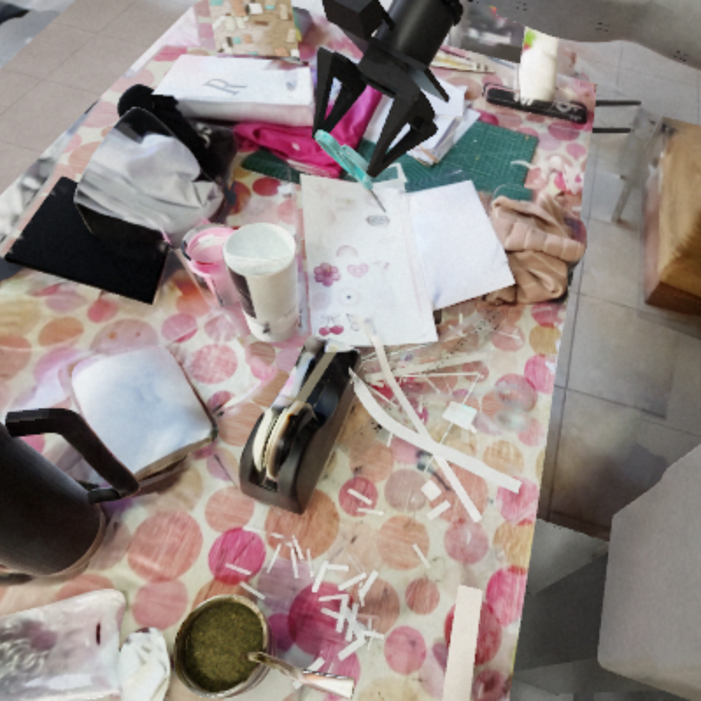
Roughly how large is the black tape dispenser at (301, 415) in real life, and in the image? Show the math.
Physical size ≈ 20.5 cm
Opposite edges: (264, 502), (334, 340)
Apparent size = √((334 - 264)² + (502 - 340)²) = 176 px
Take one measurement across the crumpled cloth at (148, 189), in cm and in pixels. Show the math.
Physical size ≈ 19.0 cm
Opposite edges: (99, 238), (189, 149)
Apparent size = √((189 - 99)² + (238 - 149)²) = 127 px
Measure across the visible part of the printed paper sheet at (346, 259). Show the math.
Physical size ≈ 16.9 cm
Opposite edges: (306, 262), (420, 254)
Apparent size = √((420 - 306)² + (262 - 254)²) = 114 px
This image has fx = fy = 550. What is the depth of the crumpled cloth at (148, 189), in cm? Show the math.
Depth = focal length · physical size / apparent size = 550 · 19.0 / 127 = 82.3 cm
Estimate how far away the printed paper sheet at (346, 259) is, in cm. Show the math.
Depth = focal length · physical size / apparent size = 550 · 16.9 / 114 = 81.5 cm
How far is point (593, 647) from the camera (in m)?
0.624
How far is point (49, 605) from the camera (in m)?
0.547
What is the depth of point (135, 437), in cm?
63.4
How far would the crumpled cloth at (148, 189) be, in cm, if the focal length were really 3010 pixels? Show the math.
Depth = focal length · physical size / apparent size = 3010 · 19.0 / 127 = 450.3 cm
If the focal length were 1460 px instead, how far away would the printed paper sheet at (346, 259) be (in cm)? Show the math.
Depth = focal length · physical size / apparent size = 1460 · 16.9 / 114 = 216.4 cm
